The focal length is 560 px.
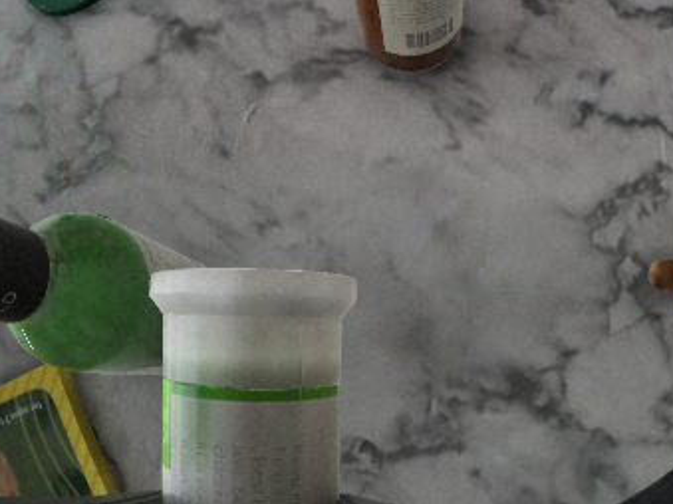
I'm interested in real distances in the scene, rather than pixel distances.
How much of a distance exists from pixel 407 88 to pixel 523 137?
0.057 metres

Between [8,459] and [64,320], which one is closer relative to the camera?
[64,320]

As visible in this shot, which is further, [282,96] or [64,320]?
[282,96]

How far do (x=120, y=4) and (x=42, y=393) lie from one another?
8.56 inches

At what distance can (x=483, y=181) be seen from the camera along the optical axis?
233mm

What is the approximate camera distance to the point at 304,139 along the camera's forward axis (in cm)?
24.8

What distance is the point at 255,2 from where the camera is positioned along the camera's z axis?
0.874ft

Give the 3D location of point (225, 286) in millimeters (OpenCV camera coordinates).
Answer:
(-15, 5, 76)

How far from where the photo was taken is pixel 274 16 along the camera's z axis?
26.3cm

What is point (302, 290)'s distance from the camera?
0.256 feet

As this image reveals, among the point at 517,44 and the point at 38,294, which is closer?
the point at 38,294

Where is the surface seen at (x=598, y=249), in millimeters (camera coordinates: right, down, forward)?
(111, 3, 220)

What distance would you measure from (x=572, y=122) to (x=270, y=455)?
0.693 feet

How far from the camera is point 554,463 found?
0.207 m

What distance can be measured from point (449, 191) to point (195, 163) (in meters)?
0.117

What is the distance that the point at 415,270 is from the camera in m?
0.230

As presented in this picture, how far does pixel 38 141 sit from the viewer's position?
0.884ft
